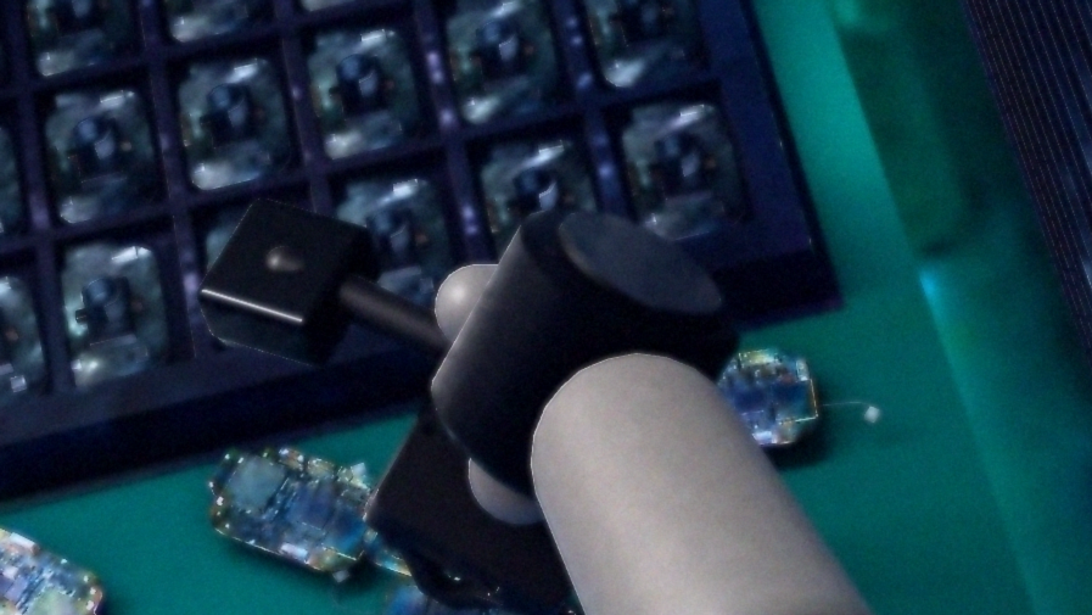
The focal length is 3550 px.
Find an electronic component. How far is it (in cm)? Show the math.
Position in the image: (121, 326)
Edges: (63, 317), (163, 301)
Size in the image = √((163 - 63)² + (317 - 301)²) = 101 px
Physical size ≈ 3.6 cm
Distance from the camera = focal length · physical size / size in the image = 3550 · 3.6 / 101 = 126.5 cm
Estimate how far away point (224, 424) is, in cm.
126.0
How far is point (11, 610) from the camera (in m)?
1.172
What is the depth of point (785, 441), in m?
1.219
